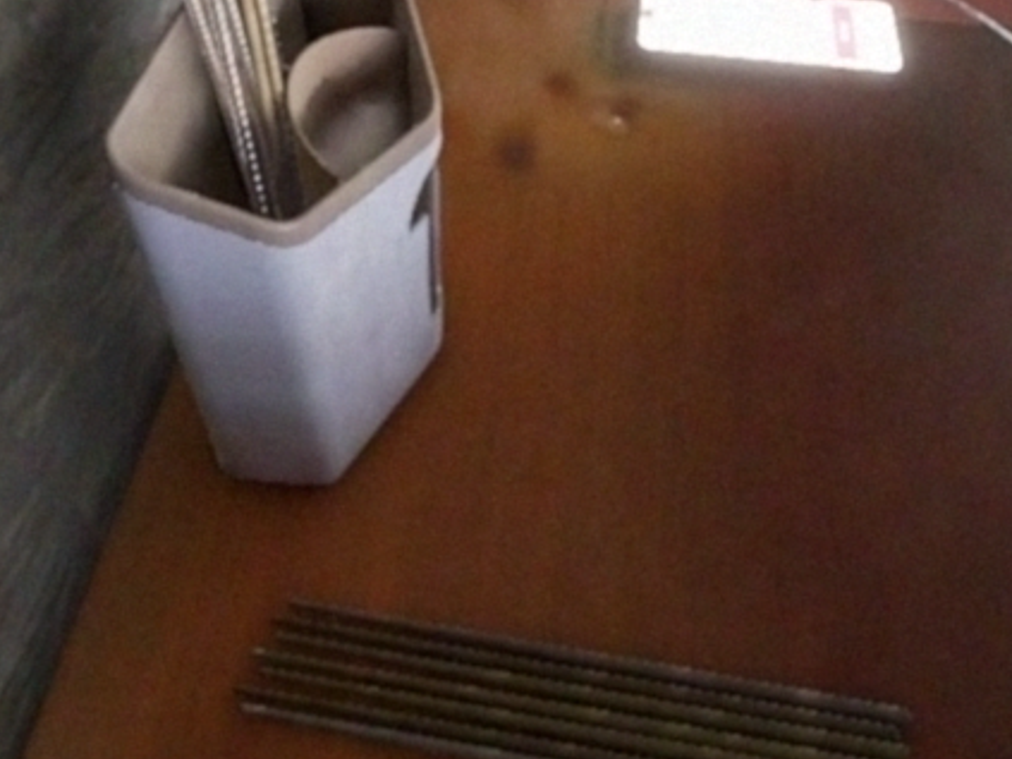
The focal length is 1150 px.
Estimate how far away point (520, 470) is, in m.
0.46
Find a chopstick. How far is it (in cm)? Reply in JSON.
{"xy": [632, 743], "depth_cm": 38.5}
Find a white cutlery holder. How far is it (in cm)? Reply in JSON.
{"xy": [283, 369], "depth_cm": 39.5}
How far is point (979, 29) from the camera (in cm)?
71.1
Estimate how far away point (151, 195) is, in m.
0.34
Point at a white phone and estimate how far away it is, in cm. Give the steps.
Position in the image: (704, 15)
Endpoints: (634, 20), (901, 44)
Size in the image = sqrt((901 - 634)**2 + (44 - 20)**2) = 268 px
Actual size ~ 15.8 cm
Distance from the camera = focal length * actual size / size in the image = 1150 * 15.8 / 268 = 67.8 cm
